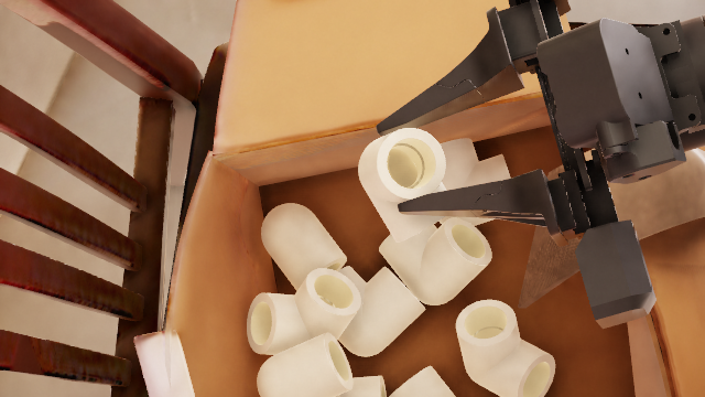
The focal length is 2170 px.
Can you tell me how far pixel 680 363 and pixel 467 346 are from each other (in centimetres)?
12.9

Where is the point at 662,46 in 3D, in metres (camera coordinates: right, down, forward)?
(0.137, -0.067, 0.958)

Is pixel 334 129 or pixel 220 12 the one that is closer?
pixel 334 129

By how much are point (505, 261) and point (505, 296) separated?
0.019 m

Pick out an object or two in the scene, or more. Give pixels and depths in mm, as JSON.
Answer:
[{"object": "white pipe fitting", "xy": [401, 173], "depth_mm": 1036}, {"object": "pipe elbow", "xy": [513, 356], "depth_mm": 1175}]

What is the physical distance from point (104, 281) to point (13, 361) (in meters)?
0.140

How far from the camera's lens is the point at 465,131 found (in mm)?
1188

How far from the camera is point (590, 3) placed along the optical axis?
1985 mm

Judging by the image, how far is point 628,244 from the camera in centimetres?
95.5

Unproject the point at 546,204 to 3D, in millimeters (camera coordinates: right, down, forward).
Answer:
(86, 3, 961)

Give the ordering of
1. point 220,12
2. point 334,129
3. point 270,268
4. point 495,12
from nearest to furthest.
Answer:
point 495,12
point 334,129
point 270,268
point 220,12

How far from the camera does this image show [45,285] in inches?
53.04

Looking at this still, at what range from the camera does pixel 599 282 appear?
3.117 feet

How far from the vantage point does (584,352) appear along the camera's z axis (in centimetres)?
121.5

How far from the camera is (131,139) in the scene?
6.461ft

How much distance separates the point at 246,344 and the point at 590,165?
0.276 m

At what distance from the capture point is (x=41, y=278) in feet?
4.398

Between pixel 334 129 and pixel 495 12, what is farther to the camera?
pixel 334 129
